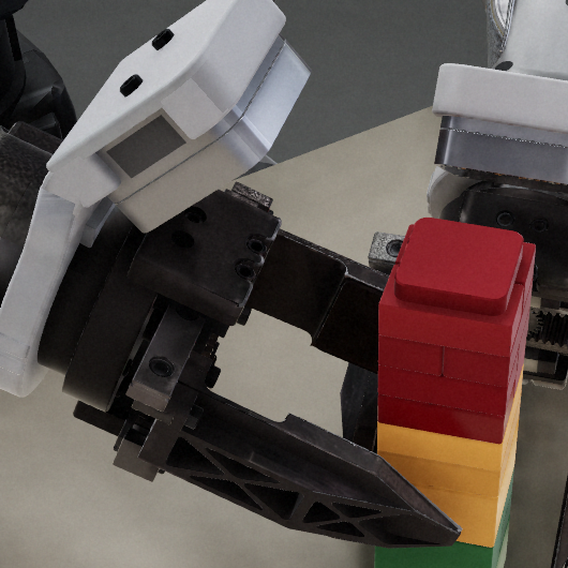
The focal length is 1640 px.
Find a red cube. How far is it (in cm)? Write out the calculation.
Location: (479, 344)
Edges: (435, 432), (469, 224)
Apparent size = √((469 − 435)² + (432 − 224)²) = 211 px
Real size ≈ 5.2 cm
Distance = focal length × real size / apparent size = 1640 × 5.2 / 211 = 40.4 cm
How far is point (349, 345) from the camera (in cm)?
44.5
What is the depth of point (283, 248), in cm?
43.3
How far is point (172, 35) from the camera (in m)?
0.37
